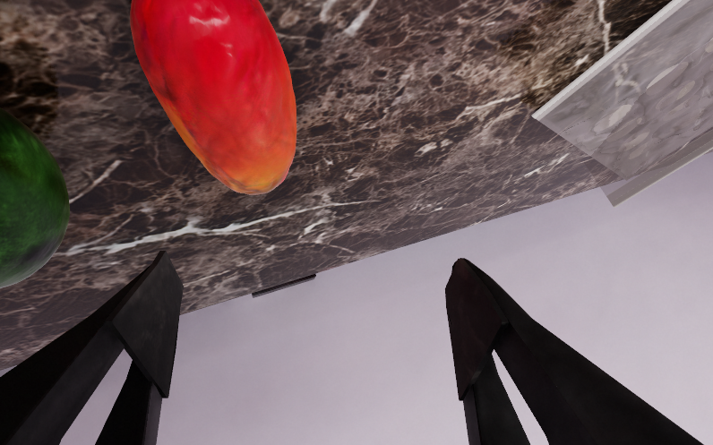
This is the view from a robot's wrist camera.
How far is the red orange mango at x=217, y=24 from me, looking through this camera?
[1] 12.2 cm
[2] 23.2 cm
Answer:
[1]
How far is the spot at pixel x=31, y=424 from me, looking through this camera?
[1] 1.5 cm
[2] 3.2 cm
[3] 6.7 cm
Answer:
[3]
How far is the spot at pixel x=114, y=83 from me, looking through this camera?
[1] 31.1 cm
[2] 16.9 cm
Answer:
[2]
